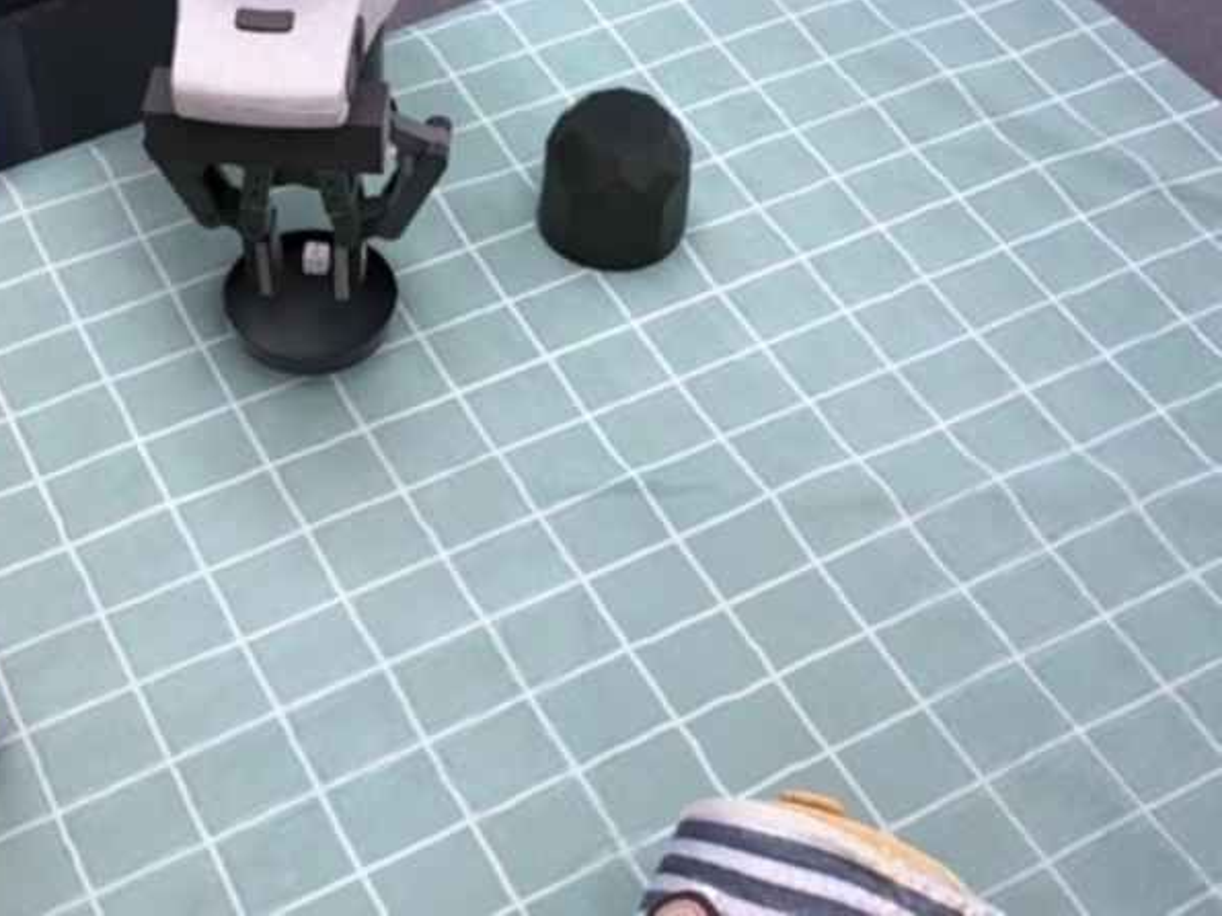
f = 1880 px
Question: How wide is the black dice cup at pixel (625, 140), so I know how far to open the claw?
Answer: 2.8 inches

